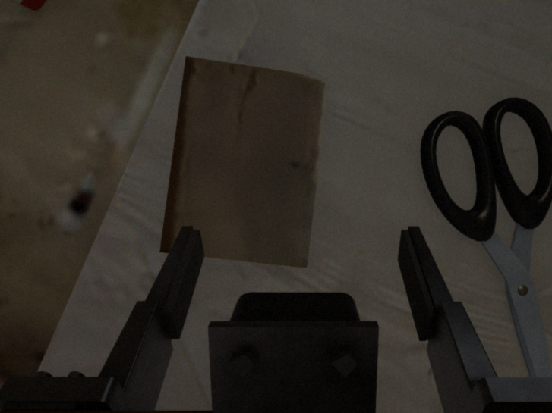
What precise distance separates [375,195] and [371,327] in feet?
0.543

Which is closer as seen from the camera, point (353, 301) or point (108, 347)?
point (353, 301)

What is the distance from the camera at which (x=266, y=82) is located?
0.640 feet

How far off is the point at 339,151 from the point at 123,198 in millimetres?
117

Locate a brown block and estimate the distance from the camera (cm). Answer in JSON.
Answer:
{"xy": [236, 165], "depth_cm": 19.3}

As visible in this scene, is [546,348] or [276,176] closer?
[276,176]

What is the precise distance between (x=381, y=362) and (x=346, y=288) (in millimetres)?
45

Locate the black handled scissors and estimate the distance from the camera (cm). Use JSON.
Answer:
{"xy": [522, 305], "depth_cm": 21.4}

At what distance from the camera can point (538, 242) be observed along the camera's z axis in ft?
0.731

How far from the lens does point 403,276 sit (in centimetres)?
15.6

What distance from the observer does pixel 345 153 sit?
0.223 meters

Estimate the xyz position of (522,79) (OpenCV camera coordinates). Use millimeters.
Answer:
(142, -74, 227)

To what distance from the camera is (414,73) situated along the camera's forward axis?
226 millimetres

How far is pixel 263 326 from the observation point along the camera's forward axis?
0.212ft

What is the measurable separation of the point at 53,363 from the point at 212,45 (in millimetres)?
184

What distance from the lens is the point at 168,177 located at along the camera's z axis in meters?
0.220

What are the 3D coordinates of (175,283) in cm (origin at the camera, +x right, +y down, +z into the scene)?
(-3.4, 2.6, 14.0)

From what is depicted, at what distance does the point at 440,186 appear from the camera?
21.1 cm

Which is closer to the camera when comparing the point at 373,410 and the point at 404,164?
the point at 373,410
